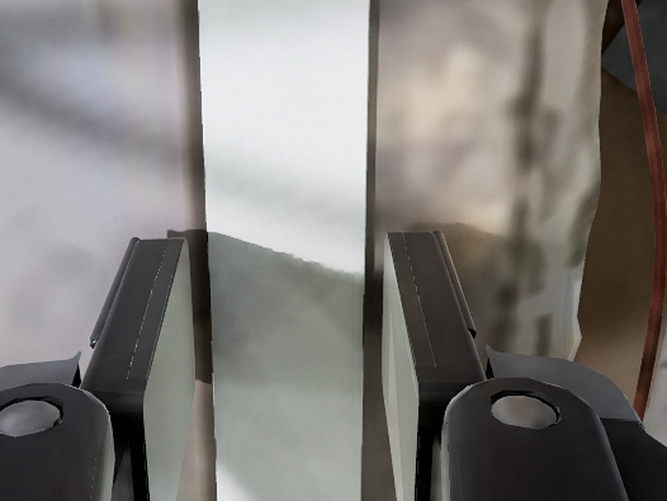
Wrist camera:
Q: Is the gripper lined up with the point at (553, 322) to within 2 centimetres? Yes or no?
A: no
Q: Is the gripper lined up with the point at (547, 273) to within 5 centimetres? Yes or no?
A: yes
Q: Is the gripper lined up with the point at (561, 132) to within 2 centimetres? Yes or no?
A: no
